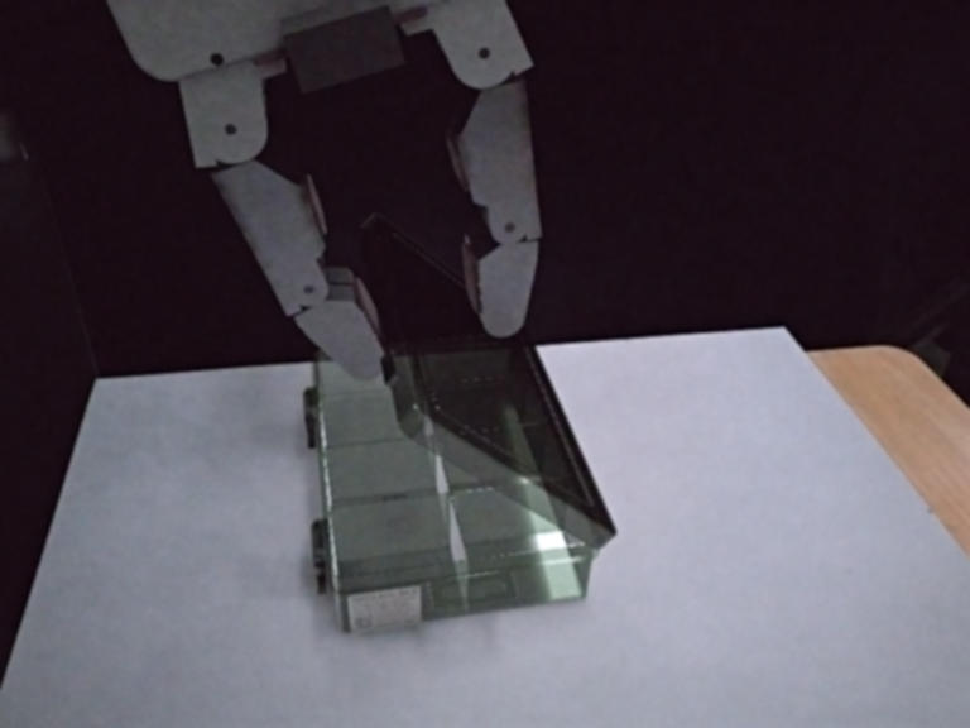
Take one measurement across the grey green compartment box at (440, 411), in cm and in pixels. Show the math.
Real size ≈ 15.3 cm
Endpoints: (307, 432), (556, 394)
Size in the image = √((556 - 307)² + (432 - 394)²) = 252 px
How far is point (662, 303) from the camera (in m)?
1.691
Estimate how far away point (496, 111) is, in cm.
38.2
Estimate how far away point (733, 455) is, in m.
0.559
